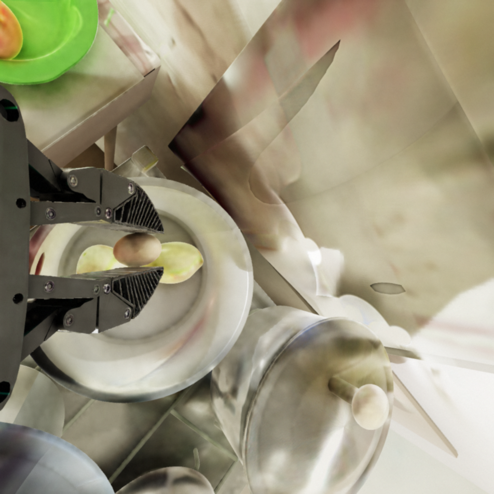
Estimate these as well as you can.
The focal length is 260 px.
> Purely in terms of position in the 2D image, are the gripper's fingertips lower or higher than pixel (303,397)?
The gripper's fingertips are higher in the 2D image.
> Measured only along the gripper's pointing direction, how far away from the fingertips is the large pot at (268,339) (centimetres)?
Only counting the approach direction, the large pot at (268,339) is forward of the fingertip plane by 13 centimetres.
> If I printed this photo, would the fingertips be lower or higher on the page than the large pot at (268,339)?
The fingertips are higher in the photo.
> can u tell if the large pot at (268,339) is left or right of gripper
Aligning the TCP with the large pot at (268,339) requires a shift to the right.
